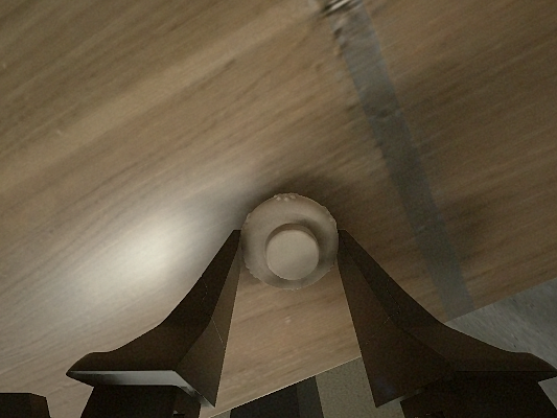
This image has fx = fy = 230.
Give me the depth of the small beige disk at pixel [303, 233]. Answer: I'd estimate 4.1 inches.
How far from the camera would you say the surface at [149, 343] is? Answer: It's roughly 2.5 inches from the lens.
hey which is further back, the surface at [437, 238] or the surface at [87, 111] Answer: I'd go with the surface at [437, 238].
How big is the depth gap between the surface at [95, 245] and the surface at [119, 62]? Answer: By about 0.9 inches.
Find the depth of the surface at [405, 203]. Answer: It's about 5.7 inches away.
